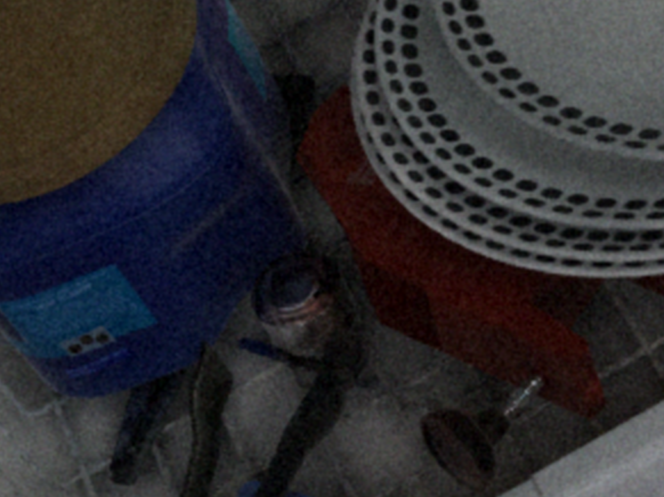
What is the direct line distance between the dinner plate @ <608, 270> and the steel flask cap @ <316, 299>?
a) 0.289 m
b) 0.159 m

b) 0.159 m

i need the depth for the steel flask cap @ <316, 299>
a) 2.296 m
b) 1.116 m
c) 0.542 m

b) 1.116 m

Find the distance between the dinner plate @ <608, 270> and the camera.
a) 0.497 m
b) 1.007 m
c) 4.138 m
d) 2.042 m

b) 1.007 m

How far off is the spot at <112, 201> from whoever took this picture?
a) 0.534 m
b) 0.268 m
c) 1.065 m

c) 1.065 m

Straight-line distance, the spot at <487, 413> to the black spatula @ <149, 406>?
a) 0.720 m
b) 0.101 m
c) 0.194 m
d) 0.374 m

c) 0.194 m

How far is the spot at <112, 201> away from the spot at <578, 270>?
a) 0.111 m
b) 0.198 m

b) 0.198 m

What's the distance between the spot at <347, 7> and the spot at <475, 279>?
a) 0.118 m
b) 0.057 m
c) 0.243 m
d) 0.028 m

c) 0.243 m

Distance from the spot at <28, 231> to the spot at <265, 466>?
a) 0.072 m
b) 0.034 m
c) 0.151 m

c) 0.151 m

